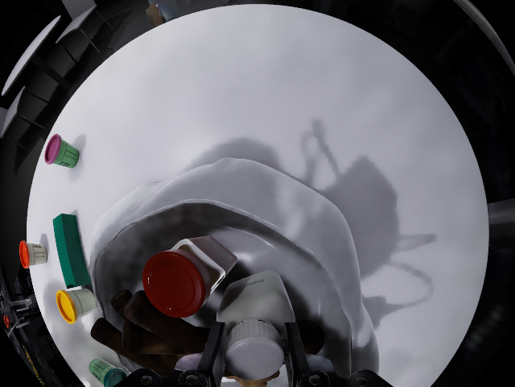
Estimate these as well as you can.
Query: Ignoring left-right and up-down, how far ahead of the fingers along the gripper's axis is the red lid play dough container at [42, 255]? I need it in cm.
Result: roughly 9.8 cm
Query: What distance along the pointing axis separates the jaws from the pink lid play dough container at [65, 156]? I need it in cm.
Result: roughly 12.6 cm
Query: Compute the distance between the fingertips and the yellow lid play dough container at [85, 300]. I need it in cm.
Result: roughly 27.1 cm
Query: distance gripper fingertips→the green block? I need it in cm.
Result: roughly 29.4 cm
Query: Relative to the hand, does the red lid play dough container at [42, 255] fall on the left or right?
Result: left
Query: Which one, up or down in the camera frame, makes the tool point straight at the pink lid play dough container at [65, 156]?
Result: up
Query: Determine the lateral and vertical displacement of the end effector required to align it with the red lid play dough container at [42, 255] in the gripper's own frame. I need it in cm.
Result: 40.4 cm to the left and 4.7 cm down
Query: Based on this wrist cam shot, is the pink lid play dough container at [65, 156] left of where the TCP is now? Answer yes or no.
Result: yes
